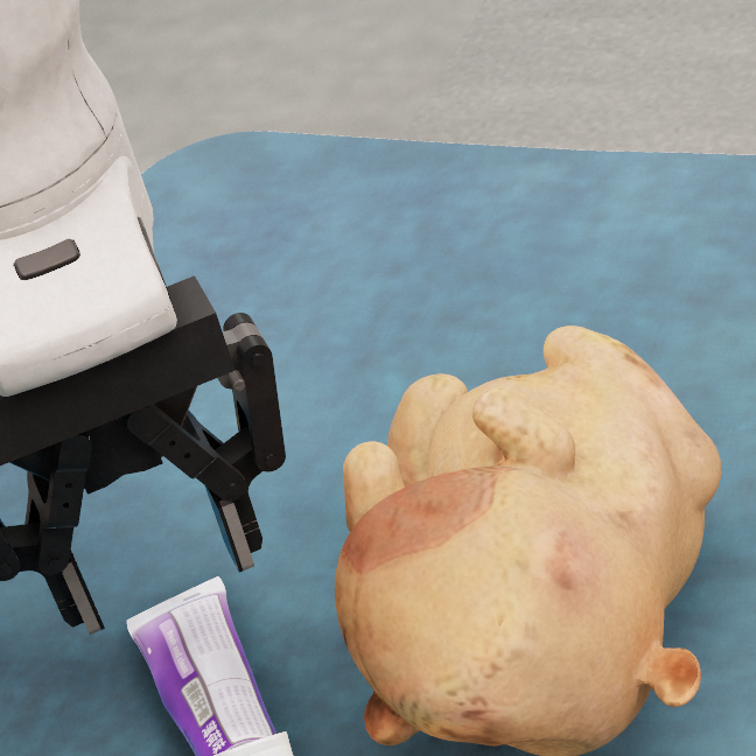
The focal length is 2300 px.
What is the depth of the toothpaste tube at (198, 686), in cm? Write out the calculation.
True span ~ 4.1 cm
Edge pixels: (163, 703), (248, 663)
Apparent span = sqrt((248 - 163)**2 + (703 - 663)**2) = 94 px
Distance from the camera = focal length * true span / apparent span = 2300 * 4.1 / 94 = 100.3 cm
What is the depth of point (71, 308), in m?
0.74
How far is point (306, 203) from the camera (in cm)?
129.8
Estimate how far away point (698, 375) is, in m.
1.11
